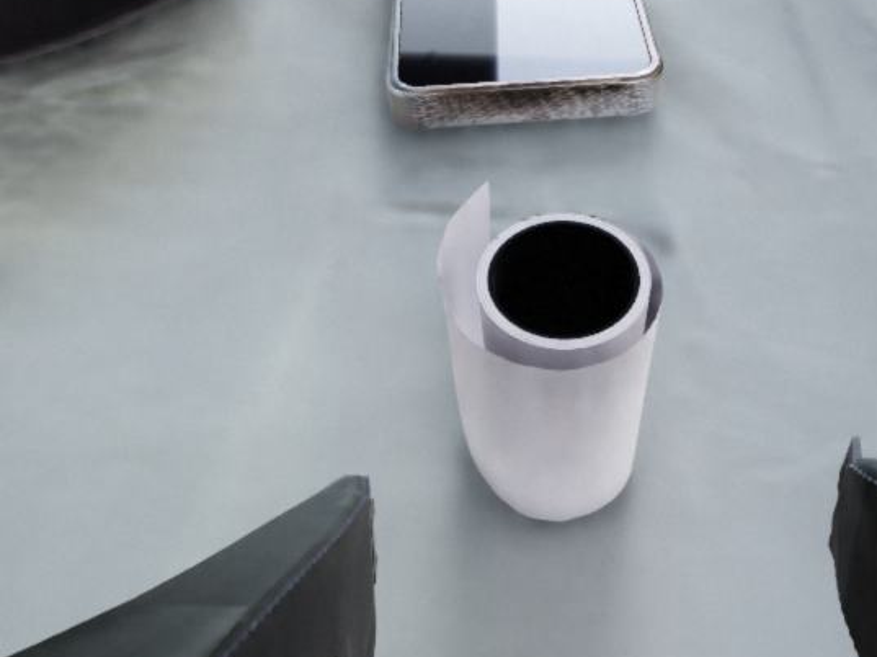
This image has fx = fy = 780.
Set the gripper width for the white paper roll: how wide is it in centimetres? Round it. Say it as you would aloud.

Three centimetres.

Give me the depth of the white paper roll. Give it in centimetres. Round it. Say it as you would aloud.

Fourteen centimetres.

